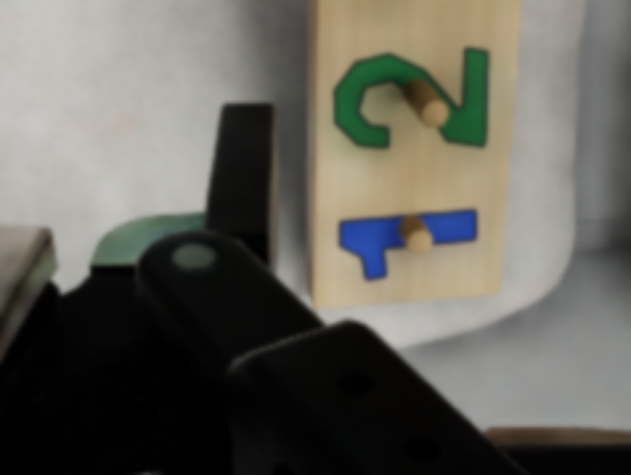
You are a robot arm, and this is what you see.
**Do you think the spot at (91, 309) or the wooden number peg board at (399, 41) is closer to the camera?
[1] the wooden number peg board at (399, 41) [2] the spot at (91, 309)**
2

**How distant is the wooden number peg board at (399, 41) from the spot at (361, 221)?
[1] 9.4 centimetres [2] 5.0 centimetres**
2

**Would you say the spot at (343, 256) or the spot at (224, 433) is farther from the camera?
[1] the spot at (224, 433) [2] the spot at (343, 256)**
2

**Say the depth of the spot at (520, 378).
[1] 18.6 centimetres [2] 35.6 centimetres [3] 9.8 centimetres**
2

